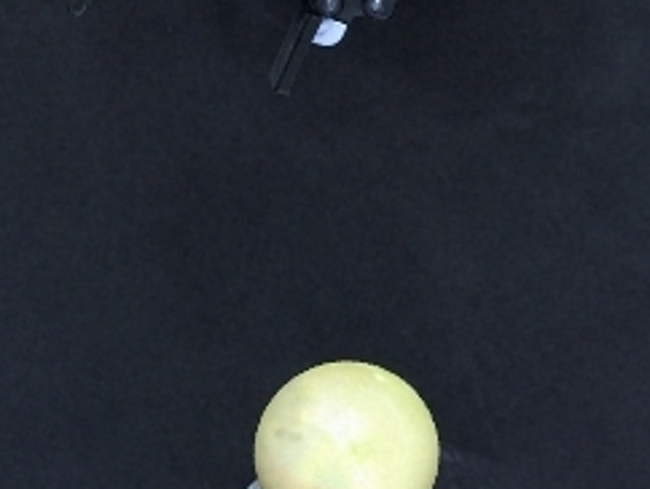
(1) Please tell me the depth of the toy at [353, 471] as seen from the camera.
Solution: 1.18 m
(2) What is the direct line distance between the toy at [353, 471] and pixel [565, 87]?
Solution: 0.39 m
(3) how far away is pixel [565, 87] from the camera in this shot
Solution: 1.51 m
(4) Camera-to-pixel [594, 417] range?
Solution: 1.44 m
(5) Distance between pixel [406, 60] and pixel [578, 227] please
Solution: 0.12 m
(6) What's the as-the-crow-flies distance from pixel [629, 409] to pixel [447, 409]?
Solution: 0.09 m
